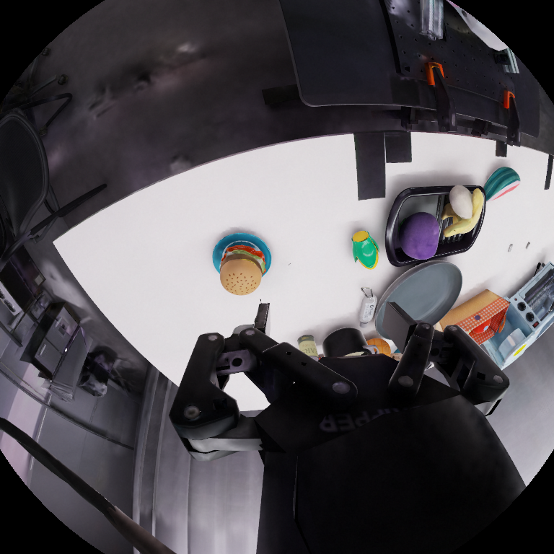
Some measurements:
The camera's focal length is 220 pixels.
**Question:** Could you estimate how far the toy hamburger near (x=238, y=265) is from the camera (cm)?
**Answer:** The toy hamburger near (x=238, y=265) lies at roughly 31.5cm from the camera.

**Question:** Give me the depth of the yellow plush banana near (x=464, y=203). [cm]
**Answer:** Seen from the camera, the yellow plush banana near (x=464, y=203) lies at a depth of 25.7cm.

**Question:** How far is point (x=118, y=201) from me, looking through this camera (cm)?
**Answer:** The camera is separated from point (x=118, y=201) by 29.0cm.

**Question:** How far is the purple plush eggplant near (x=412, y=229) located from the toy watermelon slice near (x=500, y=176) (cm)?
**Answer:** The distance from the purple plush eggplant near (x=412, y=229) to the toy watermelon slice near (x=500, y=176) is 26.2cm.

